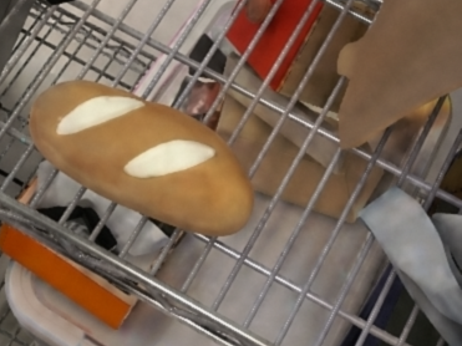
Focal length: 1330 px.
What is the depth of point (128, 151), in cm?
74.0
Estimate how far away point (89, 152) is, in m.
0.75
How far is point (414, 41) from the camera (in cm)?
81.8
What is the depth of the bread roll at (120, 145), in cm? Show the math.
Real size ≈ 13.8 cm
Endpoints: (31, 109), (253, 200)
Apparent size = √((253 - 31)² + (200 - 109)²) = 240 px
Depth = focal length × real size / apparent size = 1330 × 13.8 / 240 = 76.5 cm
